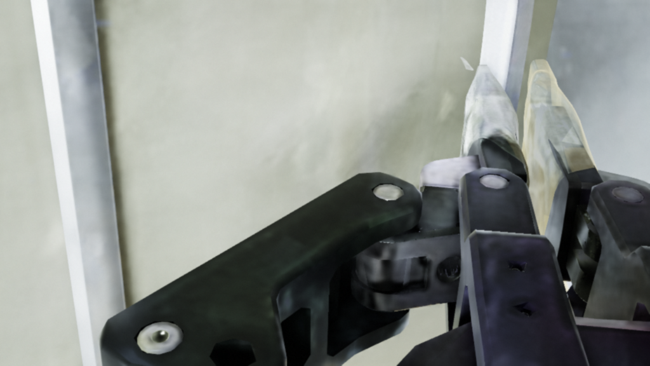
**Question:** Which is closer: pixel 539,236, pixel 242,93?
**Answer:** Should be pixel 539,236.

**Question:** Looking at this photo, would you say pixel 11,344 is nearer to the camera than pixel 232,188? True or false?
**Answer:** true

**Question:** camera to pixel 281,215 distance pls
**Answer:** About 17.0 cm from the camera.

**Question:** Give me the range from the camera to pixel 327,175.
**Answer:** 17.9 cm from the camera.

**Question:** Tell me how far into the scene pixel 261,197 sits, measured from the camera.
**Answer:** The camera is 16.2 cm from pixel 261,197.

